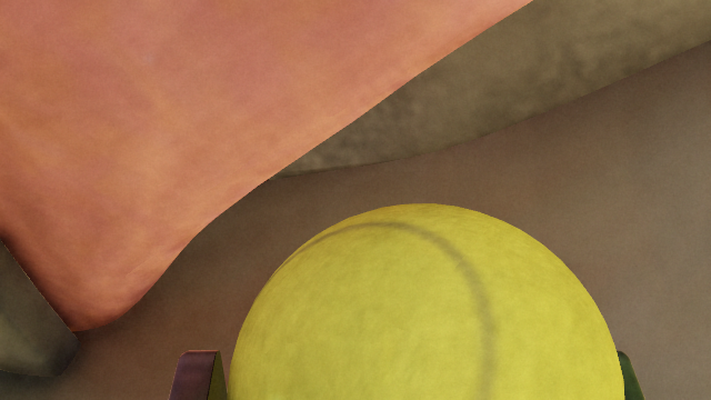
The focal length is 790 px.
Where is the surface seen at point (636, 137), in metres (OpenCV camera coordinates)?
(0.103, -0.023, 0.289)

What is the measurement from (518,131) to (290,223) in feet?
0.353

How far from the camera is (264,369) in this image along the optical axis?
0.113 metres

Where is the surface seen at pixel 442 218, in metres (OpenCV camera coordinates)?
(0.013, 0.003, 0.121)

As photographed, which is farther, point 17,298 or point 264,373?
point 17,298

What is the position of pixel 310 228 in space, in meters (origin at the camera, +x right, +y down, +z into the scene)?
(-0.020, 0.012, 0.347)

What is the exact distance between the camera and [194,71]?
19.2 centimetres

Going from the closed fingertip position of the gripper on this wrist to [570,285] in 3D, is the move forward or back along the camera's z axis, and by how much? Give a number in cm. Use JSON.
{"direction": "back", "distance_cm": 2.3}

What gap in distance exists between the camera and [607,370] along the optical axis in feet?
0.374

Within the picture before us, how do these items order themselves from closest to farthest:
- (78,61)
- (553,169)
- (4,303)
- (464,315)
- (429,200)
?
(464,315), (78,61), (4,303), (553,169), (429,200)

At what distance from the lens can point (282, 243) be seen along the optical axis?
0.348 m

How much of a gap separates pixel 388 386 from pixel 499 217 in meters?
0.212

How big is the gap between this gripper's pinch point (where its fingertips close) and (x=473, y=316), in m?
0.039

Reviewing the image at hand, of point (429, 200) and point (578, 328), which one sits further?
point (429, 200)

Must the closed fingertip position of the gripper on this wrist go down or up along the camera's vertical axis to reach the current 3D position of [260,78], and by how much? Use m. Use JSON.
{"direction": "up", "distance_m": 0.059}

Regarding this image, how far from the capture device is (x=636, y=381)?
0.125 metres

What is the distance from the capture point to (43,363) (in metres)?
0.320

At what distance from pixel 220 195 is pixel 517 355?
0.152m

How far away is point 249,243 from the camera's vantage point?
35.6 centimetres

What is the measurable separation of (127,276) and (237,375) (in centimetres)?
18.1

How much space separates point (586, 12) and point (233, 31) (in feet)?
0.525

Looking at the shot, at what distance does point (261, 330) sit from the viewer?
0.117m

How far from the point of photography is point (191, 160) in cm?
21.9

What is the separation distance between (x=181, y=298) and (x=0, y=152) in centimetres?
14.2

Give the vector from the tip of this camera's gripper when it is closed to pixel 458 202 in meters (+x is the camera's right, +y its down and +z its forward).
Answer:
(0.034, -0.028, 0.181)

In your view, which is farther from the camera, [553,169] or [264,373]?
[553,169]

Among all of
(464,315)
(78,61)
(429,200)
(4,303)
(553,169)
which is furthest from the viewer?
(429,200)
